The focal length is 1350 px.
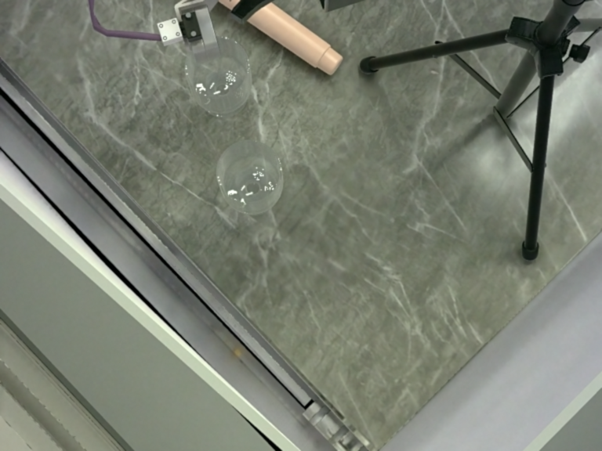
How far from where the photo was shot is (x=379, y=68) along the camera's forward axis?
148.1cm

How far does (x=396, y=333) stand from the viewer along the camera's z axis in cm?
147.2

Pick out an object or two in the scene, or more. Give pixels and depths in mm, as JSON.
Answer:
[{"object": "black music stand", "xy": [524, 31], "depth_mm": 1217}, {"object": "clear wine glass", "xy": [248, 171], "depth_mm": 1459}, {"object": "peach coloured microphone", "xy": [266, 16], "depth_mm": 1491}]

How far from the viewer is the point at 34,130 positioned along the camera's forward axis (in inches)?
60.98

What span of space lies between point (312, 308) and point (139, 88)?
31.6 centimetres

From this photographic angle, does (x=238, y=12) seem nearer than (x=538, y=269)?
Yes

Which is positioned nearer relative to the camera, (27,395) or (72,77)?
(27,395)

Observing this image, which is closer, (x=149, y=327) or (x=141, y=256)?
(x=149, y=327)

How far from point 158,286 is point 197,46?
1.396 ft

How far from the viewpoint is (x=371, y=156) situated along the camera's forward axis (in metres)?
1.502

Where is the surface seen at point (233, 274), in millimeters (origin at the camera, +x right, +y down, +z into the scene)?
(-75, 54, 1483)

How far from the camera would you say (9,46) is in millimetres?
1524

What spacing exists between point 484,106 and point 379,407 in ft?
1.165

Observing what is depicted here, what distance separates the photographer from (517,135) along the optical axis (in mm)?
1504

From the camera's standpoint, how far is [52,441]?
666mm

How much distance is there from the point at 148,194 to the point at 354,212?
0.754 feet

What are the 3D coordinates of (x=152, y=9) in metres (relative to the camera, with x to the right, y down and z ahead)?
(-0.169, -0.245, 1.529)

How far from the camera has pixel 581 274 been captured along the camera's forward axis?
1.200m
